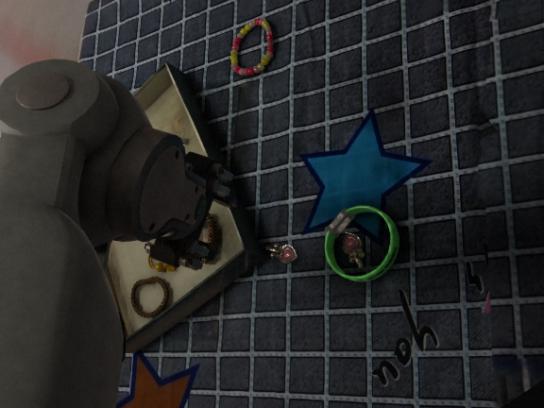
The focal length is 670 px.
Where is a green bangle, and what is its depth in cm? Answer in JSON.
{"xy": [343, 223], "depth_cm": 63.3}
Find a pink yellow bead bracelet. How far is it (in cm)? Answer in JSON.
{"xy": [234, 57], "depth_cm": 78.5}
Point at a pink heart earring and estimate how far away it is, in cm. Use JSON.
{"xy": [282, 251], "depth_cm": 67.9}
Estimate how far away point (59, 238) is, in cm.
27.1
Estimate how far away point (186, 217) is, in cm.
38.8
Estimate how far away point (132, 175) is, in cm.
31.9
